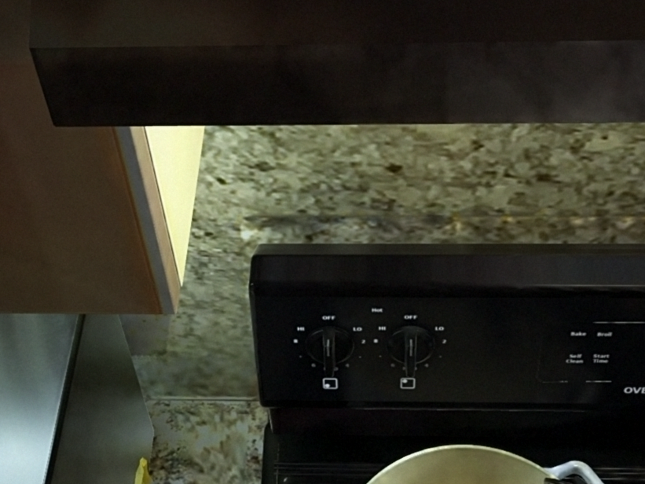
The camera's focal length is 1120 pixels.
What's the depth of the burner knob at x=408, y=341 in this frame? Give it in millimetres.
986
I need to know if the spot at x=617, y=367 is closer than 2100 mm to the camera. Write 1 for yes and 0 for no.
1
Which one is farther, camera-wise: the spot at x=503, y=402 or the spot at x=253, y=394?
spot at x=253, y=394
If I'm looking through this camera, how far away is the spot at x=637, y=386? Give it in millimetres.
1034
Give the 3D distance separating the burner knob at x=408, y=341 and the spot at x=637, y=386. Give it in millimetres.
224
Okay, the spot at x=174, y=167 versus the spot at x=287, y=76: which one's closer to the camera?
spot at x=287, y=76
